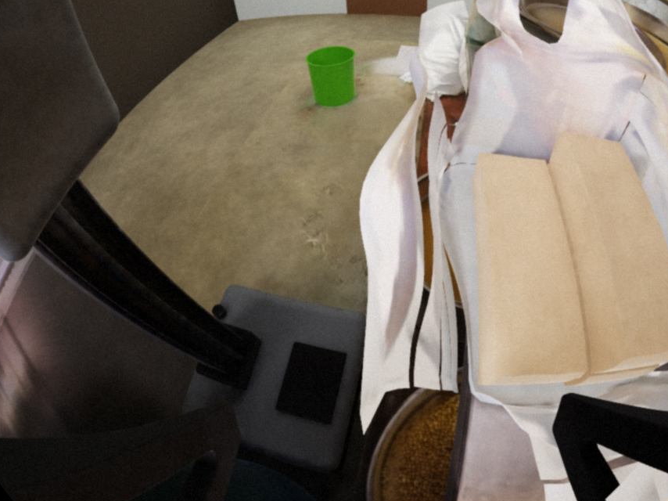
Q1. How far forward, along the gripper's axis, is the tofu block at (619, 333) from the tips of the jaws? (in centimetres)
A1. Roughly 9 cm.

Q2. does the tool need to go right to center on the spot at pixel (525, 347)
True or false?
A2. True

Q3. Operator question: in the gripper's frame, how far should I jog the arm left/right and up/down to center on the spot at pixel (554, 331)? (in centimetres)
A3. To center the spot at pixel (554, 331) on the tool axis, the gripper moves 12 cm to the right and 4 cm down.

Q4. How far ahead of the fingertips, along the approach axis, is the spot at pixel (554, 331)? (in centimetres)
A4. It's 13 cm.

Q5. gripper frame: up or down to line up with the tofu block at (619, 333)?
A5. You'd move down.

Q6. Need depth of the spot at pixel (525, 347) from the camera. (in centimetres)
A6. Depth: 20 cm.

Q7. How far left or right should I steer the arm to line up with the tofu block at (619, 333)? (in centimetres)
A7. From here, 15 cm to the right.

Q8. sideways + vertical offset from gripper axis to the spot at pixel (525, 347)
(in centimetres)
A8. It's 10 cm to the right and 5 cm down in the gripper's frame.

